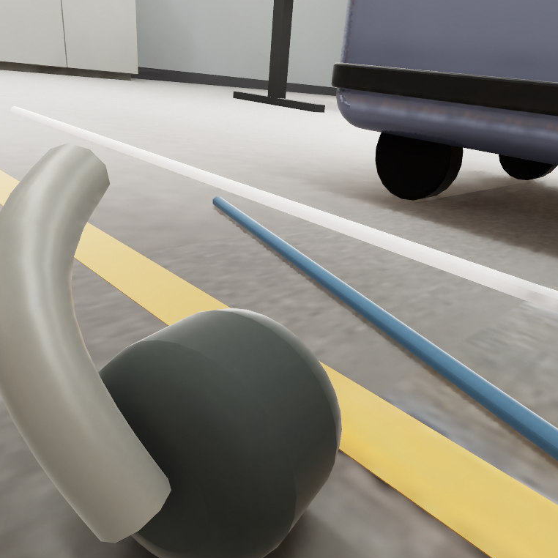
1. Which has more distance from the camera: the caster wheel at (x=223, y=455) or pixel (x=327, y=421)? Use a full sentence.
Given pixel (x=327, y=421) and the caster wheel at (x=223, y=455), the farther one from the lens is pixel (x=327, y=421).
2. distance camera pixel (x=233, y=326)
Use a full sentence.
By my estimate, pixel (x=233, y=326) is 146 mm from the camera.
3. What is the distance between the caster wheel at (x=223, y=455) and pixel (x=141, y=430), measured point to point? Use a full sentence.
The estimated distance from pixel (x=141, y=430) to the caster wheel at (x=223, y=455) is 24 mm.
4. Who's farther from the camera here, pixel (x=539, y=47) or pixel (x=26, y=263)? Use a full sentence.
Looking at pixel (x=539, y=47) and pixel (x=26, y=263), the one further back is pixel (x=539, y=47).
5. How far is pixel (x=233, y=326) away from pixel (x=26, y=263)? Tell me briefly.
The distance from pixel (x=233, y=326) to pixel (x=26, y=263) is 56 mm.
